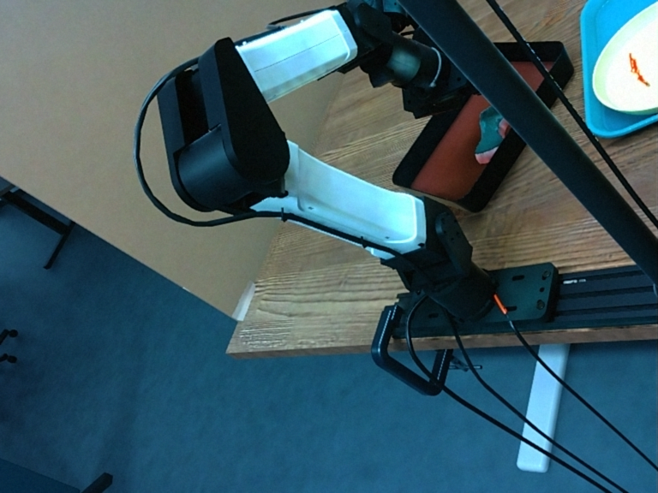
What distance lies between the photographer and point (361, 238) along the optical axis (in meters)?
0.702

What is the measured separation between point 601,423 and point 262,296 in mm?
775

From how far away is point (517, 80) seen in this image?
18.78 inches

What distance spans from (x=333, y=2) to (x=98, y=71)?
60.7 centimetres

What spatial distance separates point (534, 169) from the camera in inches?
36.56

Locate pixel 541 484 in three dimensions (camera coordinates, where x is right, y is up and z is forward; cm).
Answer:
(45.1, -50.6, 150.2)

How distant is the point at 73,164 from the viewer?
1.114m

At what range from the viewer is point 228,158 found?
1.863ft

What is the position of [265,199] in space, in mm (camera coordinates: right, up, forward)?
(-56, 41, 623)

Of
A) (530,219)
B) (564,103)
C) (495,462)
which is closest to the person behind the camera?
(564,103)

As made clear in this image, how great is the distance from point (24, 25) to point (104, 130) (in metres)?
0.196

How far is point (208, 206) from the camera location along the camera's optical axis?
62.4 cm

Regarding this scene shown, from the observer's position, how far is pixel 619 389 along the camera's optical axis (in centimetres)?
149.0

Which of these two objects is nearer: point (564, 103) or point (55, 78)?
point (564, 103)

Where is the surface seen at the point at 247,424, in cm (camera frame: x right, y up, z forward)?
(-27.7, -60.4, 239.0)

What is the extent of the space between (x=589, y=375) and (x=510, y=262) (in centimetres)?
81.8

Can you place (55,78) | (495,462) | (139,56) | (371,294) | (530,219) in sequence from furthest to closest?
1. (495,462)
2. (139,56)
3. (55,78)
4. (371,294)
5. (530,219)

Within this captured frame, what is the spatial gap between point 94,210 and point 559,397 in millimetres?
1065

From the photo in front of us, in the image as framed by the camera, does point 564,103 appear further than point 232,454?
No

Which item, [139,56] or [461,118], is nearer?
[461,118]

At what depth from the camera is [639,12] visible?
37.01 inches

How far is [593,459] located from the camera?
1.449 metres

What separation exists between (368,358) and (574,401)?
0.710m
